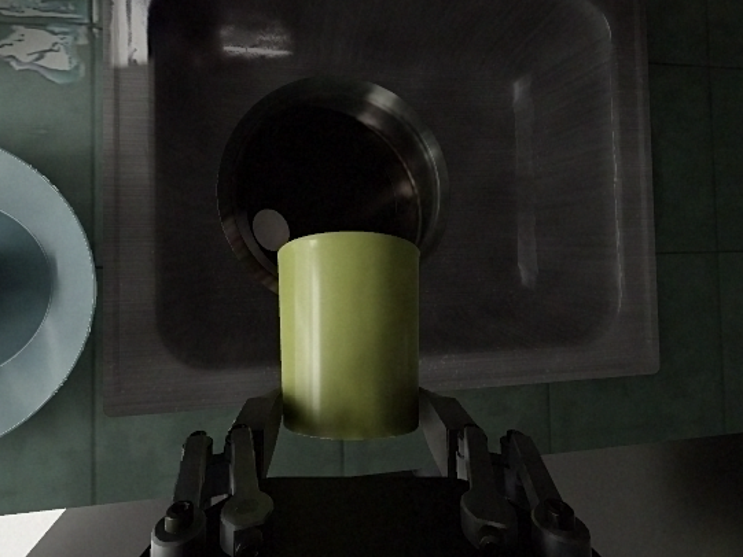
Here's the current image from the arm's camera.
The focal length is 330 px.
For the yellow-green cup at pixel column 345, row 377, the width is 7 cm.
